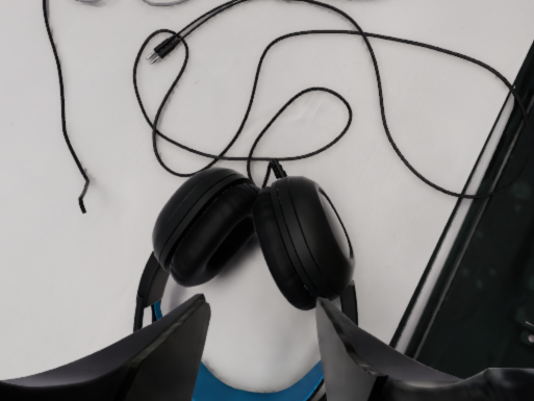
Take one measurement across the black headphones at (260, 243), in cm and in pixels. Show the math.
Physical size ≈ 15.1 cm
Edges: (153, 246), (350, 241)
Size in pixels = √((350 − 153)² + (246 − 241)²) = 197 px
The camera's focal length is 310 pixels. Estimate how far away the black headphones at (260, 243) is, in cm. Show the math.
Depth = focal length × physical size ÷ size in pixels = 310 × 15.1 ÷ 197 = 23.8 cm
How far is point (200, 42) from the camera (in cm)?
36.8
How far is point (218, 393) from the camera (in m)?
0.264
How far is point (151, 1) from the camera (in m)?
0.389
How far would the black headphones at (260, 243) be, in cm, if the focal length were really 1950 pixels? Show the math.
Depth = focal length × physical size ÷ size in pixels = 1950 × 15.1 ÷ 197 = 149.5 cm
